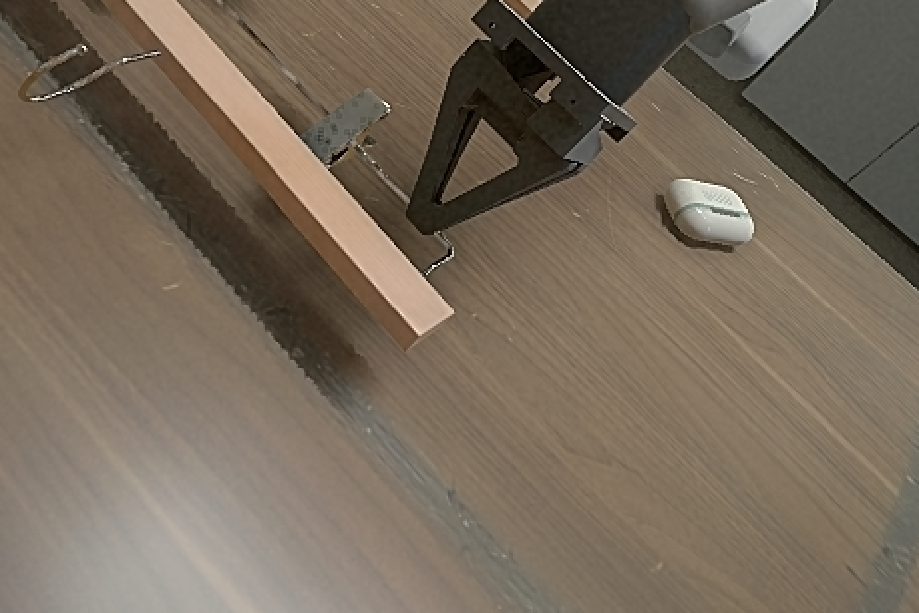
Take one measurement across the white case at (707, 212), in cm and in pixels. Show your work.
True span ≈ 5.7 cm
Edges: (666, 203), (751, 222)
Span in pixels = √((751 − 666)² + (222 − 203)²) = 87 px
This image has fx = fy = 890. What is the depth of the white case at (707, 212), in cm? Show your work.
Distance = focal length × true span ÷ span in pixels = 890 × 5.7 ÷ 87 = 58.3 cm
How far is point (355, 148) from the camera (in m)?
0.432
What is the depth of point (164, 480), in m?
0.334
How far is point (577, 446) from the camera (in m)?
0.429
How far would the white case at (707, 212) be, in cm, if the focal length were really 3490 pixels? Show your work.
Distance = focal length × true span ÷ span in pixels = 3490 × 5.7 ÷ 87 = 228.7 cm
